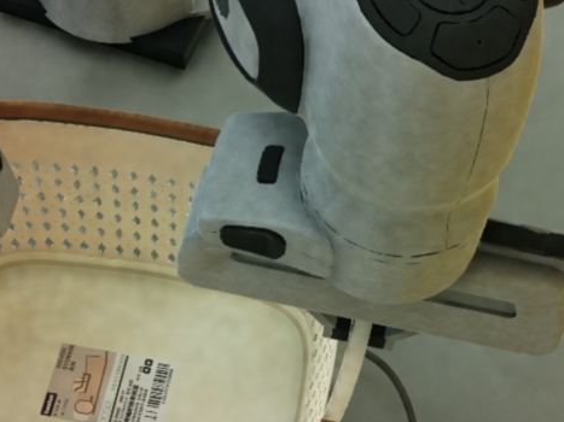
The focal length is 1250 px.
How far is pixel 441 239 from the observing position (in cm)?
52.8

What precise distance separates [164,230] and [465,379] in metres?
0.24

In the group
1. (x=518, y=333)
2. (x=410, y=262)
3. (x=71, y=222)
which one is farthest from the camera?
(x=71, y=222)

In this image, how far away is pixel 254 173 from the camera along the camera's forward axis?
0.57m

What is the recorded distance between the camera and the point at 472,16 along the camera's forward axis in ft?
1.44

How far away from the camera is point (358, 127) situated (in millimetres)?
470

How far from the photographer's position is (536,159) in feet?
3.29

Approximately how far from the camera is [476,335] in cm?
63.4

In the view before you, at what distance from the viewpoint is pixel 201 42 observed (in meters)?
1.05

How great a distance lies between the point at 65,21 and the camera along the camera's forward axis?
1.02 meters

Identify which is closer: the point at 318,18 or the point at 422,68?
the point at 422,68

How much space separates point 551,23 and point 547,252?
546mm

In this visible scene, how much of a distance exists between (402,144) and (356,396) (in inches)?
17.73

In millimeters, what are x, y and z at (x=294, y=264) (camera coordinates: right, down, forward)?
(6, 25, 574)

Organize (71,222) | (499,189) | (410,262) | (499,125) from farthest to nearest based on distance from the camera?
(499,189) → (71,222) → (410,262) → (499,125)

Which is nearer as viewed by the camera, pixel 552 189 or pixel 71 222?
pixel 71 222

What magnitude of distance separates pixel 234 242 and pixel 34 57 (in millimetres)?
516

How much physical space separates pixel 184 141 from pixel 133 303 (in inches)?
5.82

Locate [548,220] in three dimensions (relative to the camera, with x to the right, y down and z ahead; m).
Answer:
(0.209, 0.007, 0.972)

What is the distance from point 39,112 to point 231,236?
241mm

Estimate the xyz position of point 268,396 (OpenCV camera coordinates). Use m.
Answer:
(-0.009, 0.123, 0.829)

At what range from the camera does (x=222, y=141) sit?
1.927ft
